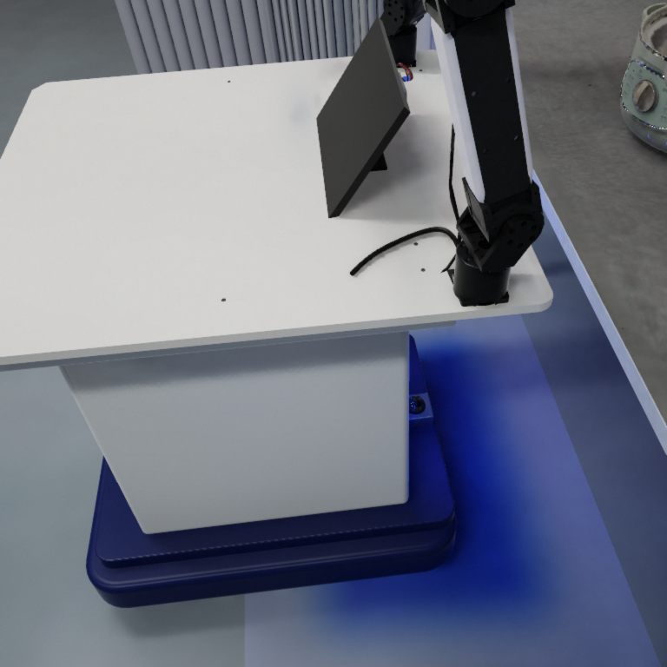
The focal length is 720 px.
Which is closer to the camera if you compare the surface at column 637, row 184 and the surface at column 654, row 561? Answer: surface at column 637, row 184
How far back from the lens is the surface at column 465, row 241? I need it in cm. Number only. Answer: 77.6
The surface at column 260, row 656 vs the surface at column 505, row 159: is the first one nearer the camera? True or false? Answer: false
Could you work out the distance between the surface at column 505, row 159 and the surface at column 465, row 241? I need it in cm. Number only. Answer: 12.4
Which object lies further away from the lens, the surface at column 48, row 584 or the surface at column 654, row 95? Answer: surface at column 48, row 584
Judging from the image, how far is the surface at column 654, row 95 from the surface at column 260, row 656? I need it in cm. Number only. Answer: 111.2
How far is it from the surface at column 48, row 584 over to the surface at column 654, row 561? I need it in cm. Number only. Answer: 118.7
